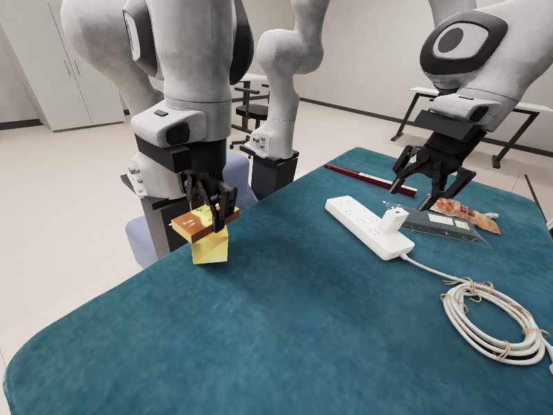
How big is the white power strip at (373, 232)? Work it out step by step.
True span ≈ 24.7 cm
Edge pixels: (328, 199), (407, 258)
Span in pixels = √((407 − 328)² + (258 − 199)²) = 99 px
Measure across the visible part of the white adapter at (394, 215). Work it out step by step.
True span ≈ 7.2 cm
Edge pixels: (384, 232), (400, 207)
Span in pixels = √((400 − 384)² + (232 − 207)²) = 30 px
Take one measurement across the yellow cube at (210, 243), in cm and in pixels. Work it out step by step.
True span ≈ 6.9 cm
Edge pixels: (191, 246), (227, 242)
Span in pixels = √((227 − 191)² + (246 − 242)²) = 36 px
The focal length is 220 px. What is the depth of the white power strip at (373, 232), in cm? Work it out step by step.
Depth = focal length × true span / span in pixels = 220 × 24.7 / 99 = 54.9 cm
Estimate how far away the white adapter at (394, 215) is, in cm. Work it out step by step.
Depth = focal length × true span / span in pixels = 220 × 7.2 / 30 = 52.8 cm
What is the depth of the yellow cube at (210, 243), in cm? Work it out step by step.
Depth = focal length × true span / span in pixels = 220 × 6.9 / 36 = 42.2 cm
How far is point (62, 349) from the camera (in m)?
0.312
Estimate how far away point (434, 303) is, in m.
0.426
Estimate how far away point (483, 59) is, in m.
0.346
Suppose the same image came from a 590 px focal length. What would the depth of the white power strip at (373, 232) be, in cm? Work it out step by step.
Depth = focal length × true span / span in pixels = 590 × 24.7 / 99 = 147.2 cm
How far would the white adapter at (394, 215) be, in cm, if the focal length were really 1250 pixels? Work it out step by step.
Depth = focal length × true span / span in pixels = 1250 × 7.2 / 30 = 300.0 cm
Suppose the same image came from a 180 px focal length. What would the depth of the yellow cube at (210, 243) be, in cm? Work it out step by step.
Depth = focal length × true span / span in pixels = 180 × 6.9 / 36 = 34.5 cm
